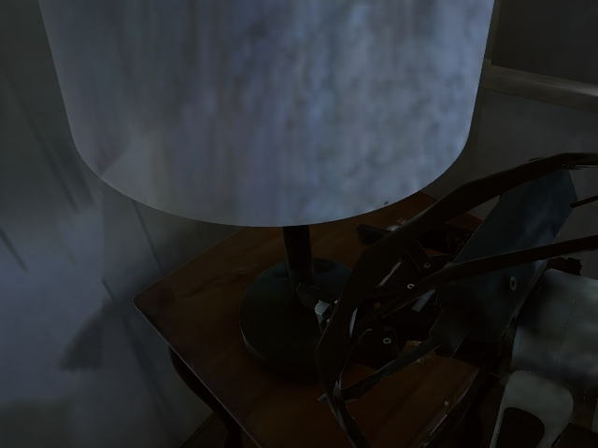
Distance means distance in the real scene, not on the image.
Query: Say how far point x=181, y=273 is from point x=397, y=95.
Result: The real-world distance between point x=181, y=273 and point x=397, y=95 is approximately 46.8 cm.
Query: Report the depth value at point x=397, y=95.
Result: The depth of point x=397, y=95 is 21.3 cm.
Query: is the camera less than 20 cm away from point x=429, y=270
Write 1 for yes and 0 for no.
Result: 0
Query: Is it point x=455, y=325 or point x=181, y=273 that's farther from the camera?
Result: Comparing point x=455, y=325 with point x=181, y=273, the object at greater depth is point x=181, y=273.
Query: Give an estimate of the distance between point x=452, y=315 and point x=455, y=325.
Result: The distance of point x=452, y=315 from point x=455, y=325 is about 0.5 cm.
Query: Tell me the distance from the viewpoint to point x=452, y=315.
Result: Relative to the camera, point x=452, y=315 sits at a depth of 22.3 cm.
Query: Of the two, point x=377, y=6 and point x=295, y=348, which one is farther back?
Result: Between point x=377, y=6 and point x=295, y=348, the one lying at greater depth is point x=295, y=348.
